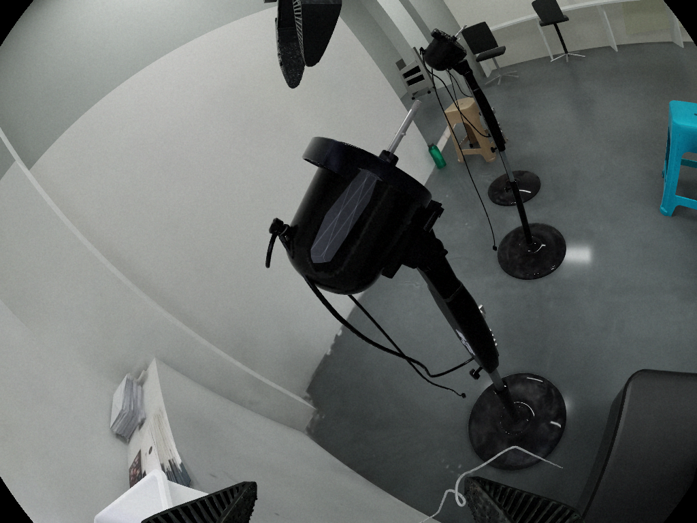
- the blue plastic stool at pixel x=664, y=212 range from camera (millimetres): 769
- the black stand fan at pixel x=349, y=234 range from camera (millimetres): 234
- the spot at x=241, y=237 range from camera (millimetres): 1339
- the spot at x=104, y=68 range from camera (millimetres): 761
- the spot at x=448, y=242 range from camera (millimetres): 1735
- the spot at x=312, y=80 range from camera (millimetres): 1582
